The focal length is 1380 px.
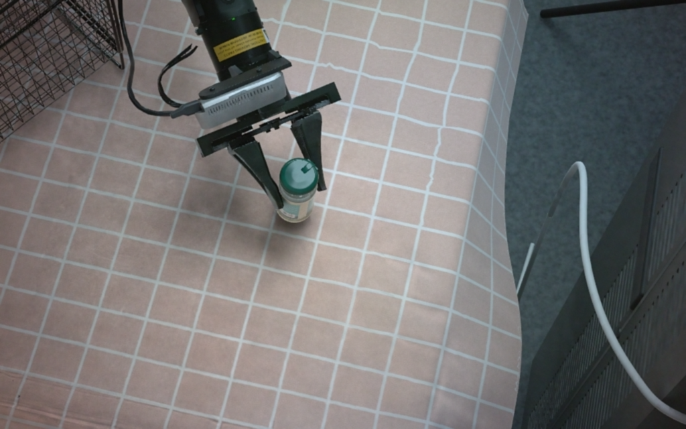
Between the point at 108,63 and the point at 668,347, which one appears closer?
the point at 668,347

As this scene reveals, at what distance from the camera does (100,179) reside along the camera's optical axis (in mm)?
1391

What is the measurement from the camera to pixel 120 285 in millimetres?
1349

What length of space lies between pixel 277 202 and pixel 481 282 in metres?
0.231

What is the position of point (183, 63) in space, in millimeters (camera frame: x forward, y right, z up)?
(1444, -167, 158)

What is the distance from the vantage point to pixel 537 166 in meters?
2.245

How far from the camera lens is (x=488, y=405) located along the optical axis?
1.332m

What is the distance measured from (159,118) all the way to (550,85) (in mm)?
1040

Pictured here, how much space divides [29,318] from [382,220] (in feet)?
1.180

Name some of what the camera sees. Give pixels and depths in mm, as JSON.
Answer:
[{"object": "black wire rack", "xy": [118, 43], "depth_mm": 1377}]

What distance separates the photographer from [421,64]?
145.5 centimetres

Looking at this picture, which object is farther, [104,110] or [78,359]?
[104,110]

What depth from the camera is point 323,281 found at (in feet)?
4.447

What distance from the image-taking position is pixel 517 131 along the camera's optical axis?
2.268 meters

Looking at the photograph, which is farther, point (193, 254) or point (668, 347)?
point (193, 254)

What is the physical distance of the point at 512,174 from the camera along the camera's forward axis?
7.342 feet

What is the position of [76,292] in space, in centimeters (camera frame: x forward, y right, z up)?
(134.3, -26.0, -7.6)

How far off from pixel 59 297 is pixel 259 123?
27.1 cm
